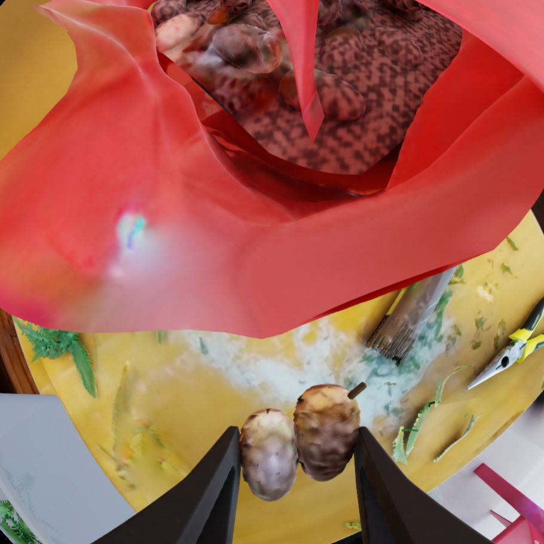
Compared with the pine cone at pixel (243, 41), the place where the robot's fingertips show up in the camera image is lower.
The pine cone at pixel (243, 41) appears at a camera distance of 8.0 centimeters.
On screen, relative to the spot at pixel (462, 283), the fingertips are lower.
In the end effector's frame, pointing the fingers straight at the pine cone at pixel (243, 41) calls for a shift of 2.1 centimeters left and 14.6 centimeters up.
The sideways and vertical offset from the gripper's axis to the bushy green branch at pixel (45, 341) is 23.4 centimeters left and 3.0 centimeters down.
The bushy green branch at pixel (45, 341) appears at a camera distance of 16.9 centimeters.
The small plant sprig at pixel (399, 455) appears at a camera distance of 18.4 centimeters.
